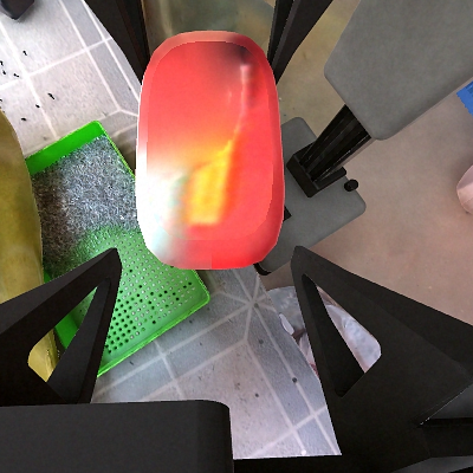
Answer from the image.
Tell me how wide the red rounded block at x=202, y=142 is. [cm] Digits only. 8.4
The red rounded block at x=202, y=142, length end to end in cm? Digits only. 14.6
